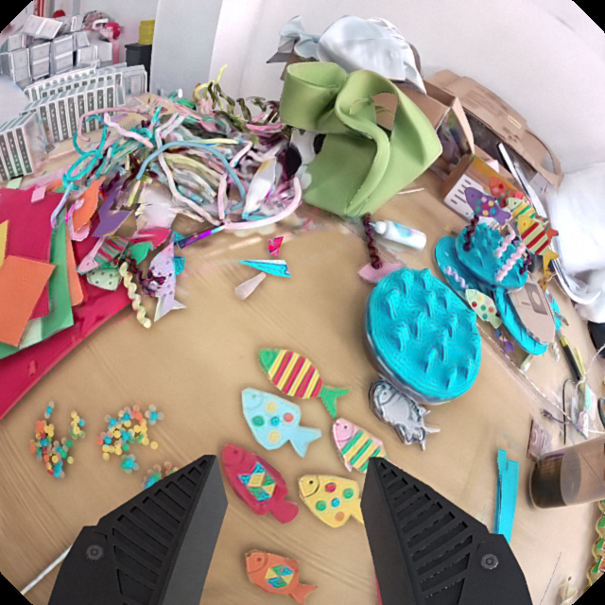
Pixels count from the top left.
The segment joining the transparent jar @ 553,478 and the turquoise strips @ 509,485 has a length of 0.062 m.
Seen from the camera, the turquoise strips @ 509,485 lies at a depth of 0.208 m.
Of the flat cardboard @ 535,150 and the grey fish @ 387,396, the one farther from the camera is the flat cardboard.
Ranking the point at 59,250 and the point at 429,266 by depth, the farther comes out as the point at 429,266.
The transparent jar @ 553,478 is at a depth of 0.185 m.
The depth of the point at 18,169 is 0.238 m.
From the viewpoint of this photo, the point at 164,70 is 0.901 m away.
